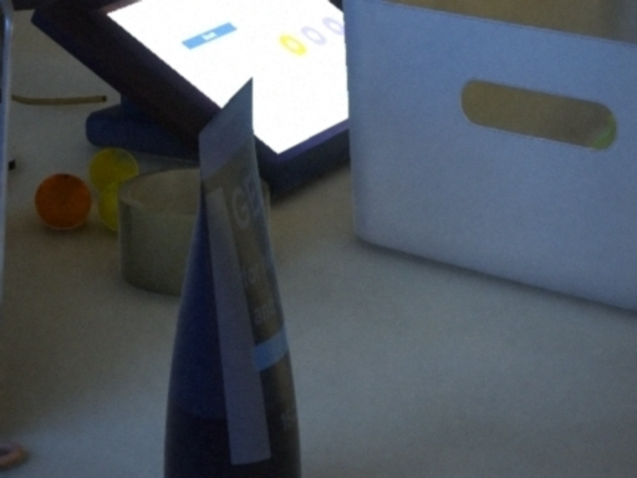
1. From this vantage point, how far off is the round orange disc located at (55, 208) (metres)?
Approximately 1.39 m.
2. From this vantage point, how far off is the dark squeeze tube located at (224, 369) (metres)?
Approximately 0.94 m.
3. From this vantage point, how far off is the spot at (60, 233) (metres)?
Approximately 1.39 m.
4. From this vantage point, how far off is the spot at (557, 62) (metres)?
Approximately 1.24 m.
